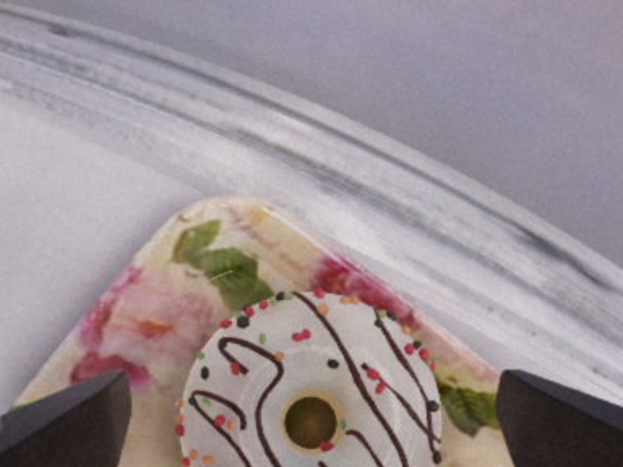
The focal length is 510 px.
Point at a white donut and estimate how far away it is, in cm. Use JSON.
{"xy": [255, 456], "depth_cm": 11.5}
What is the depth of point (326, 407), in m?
0.14
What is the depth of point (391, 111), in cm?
21.1
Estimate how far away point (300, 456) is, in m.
0.12
